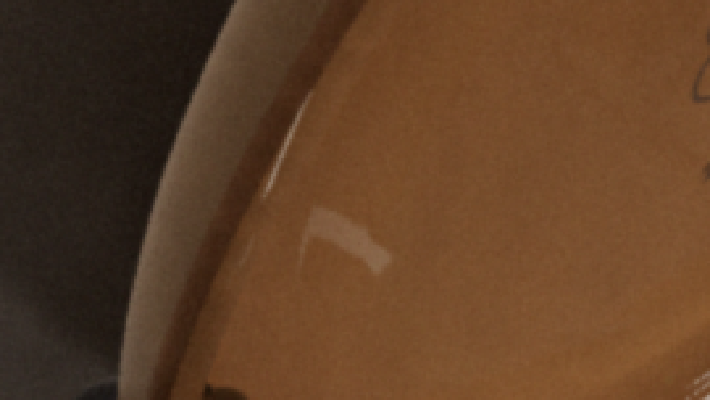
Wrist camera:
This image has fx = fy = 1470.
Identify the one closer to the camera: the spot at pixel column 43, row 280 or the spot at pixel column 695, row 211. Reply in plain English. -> Pretty sure it's the spot at pixel column 43, row 280.
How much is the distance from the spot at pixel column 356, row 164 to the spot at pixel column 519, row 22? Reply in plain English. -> Looks like 0.8 in.
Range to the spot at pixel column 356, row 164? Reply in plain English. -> The depth is 5.6 in.
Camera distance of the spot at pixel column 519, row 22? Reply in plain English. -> Close to 5.5 in.
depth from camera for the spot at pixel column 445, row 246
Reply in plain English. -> Roughly 6.4 in.
